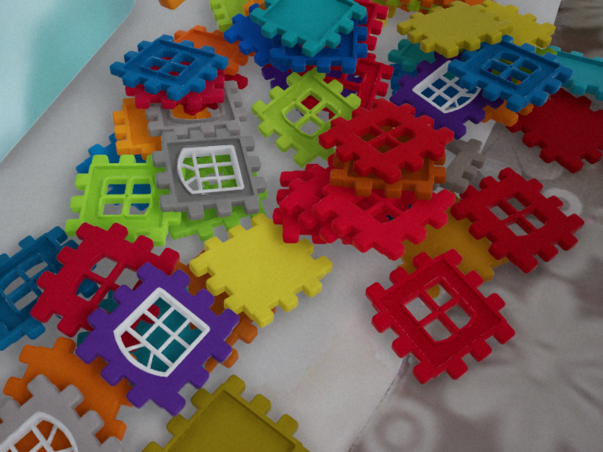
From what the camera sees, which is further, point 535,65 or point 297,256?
point 535,65

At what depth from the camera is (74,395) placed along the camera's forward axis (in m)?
0.254

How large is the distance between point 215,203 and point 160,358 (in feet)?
0.288

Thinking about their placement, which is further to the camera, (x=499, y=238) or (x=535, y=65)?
(x=535, y=65)

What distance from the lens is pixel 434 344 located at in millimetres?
278

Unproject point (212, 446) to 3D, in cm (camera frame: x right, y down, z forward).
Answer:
(-3.6, 8.9, 25.5)

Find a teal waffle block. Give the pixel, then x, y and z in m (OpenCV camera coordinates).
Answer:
(296, 20), at (-0.003, -0.121, 0.373)

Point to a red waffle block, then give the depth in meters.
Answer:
(393, 313), 0.287 meters

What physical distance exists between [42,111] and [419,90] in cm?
22.3

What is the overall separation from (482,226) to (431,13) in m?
0.155

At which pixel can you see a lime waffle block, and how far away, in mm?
(286, 130), 361 mm

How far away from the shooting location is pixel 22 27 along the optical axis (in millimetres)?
342

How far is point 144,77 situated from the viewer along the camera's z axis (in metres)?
0.356

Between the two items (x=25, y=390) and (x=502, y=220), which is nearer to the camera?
(x=25, y=390)

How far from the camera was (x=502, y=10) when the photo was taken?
1.328 ft

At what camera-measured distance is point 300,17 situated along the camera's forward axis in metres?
0.374

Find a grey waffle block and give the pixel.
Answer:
(191, 202)

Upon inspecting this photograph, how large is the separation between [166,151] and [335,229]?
0.336 ft

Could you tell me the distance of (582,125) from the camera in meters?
0.365

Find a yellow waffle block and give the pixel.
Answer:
(440, 22)

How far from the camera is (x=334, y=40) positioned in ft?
1.178

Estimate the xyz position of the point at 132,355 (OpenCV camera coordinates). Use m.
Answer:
(-0.071, 0.054, 0.266)
